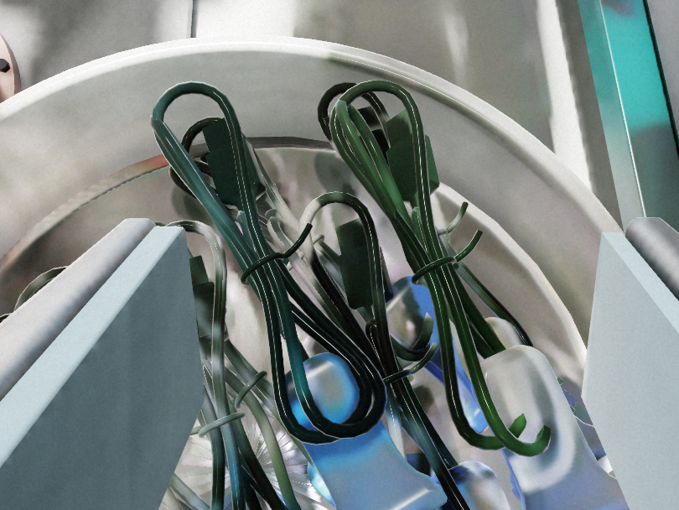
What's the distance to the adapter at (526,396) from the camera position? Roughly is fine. 20 cm.
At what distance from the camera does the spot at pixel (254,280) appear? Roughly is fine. 22 cm.
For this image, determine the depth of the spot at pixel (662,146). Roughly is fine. 38 cm.
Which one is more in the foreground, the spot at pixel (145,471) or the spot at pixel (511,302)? The spot at pixel (145,471).
